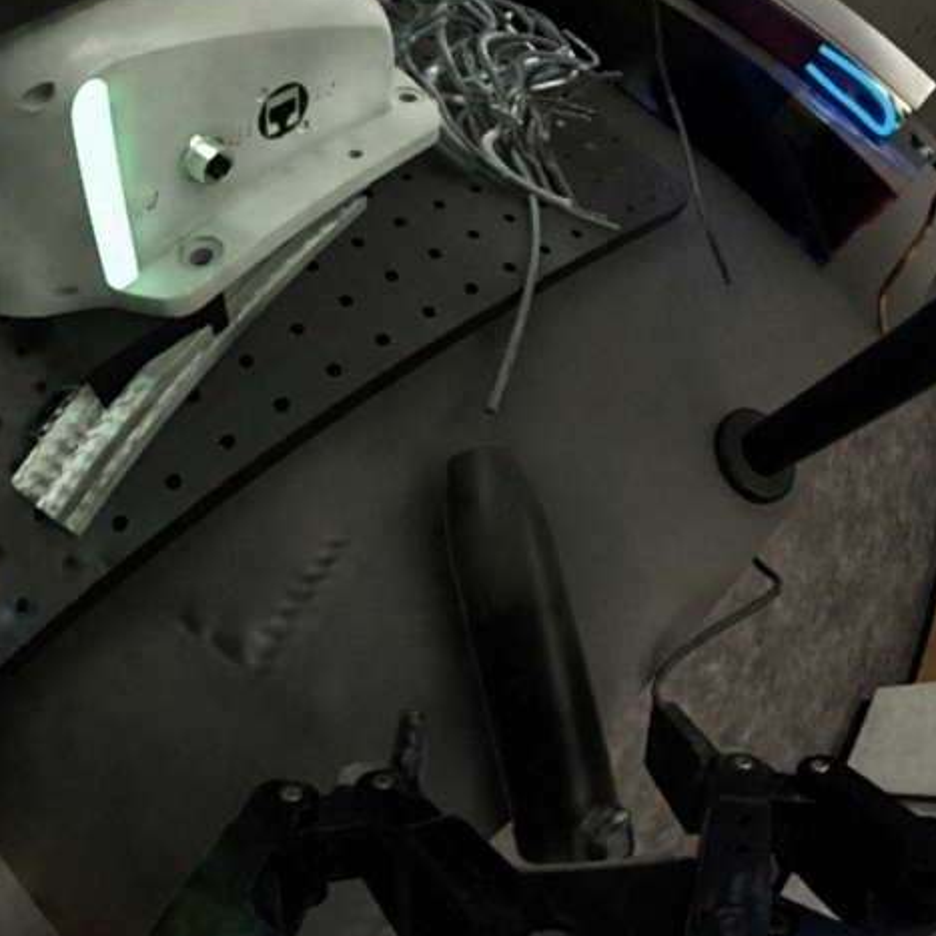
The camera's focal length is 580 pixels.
gap between jaw tips and the tapered cylinder seen at x=544, y=798? (Unit: inches) Something like 1.2 inches.
Is the spot at pixel x=361, y=684 still farther away than 2.9 inches along the line the tool tip is pointing? no
From the tips of the fingers, how far forward along the approach axis is the spot at pixel x=810, y=445? (Unit: inches) 2.7 inches more.
My hand camera: how far up or down to the spot at pixel x=552, y=794 from my aim? (Unit: inches) 1.1 inches down in the tool frame.
Check: the spot at pixel x=810, y=445 lies to the left of the end effector? no
What's the remaining forward stroke to the spot at pixel x=552, y=794? (Unit: inches) 0.2 inches forward.
In this wrist-cam shot, is the spot at pixel x=361, y=684 on the left or the right side of the fingers? Going by the photo, left.
